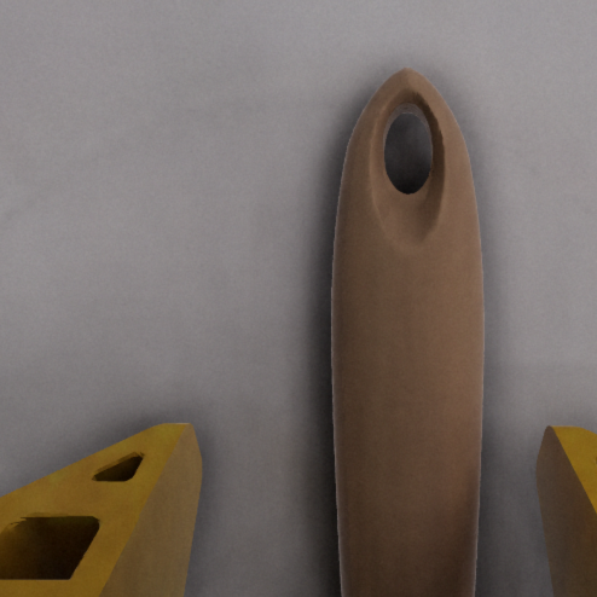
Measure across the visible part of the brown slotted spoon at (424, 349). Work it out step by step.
Real span ≈ 2.4 cm
Edges: (331, 349), (484, 349)
Apparent span = 484 − 331 = 153 px
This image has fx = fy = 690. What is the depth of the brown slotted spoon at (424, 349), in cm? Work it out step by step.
Distance = focal length × real span / apparent span = 690 × 2.4 / 153 = 10.8 cm
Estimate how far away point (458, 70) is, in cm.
11.8
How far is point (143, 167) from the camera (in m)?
0.117
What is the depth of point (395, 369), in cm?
10.1
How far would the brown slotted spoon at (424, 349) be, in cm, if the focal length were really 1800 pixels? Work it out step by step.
Distance = focal length × real span / apparent span = 1800 × 2.4 / 153 = 28.2 cm
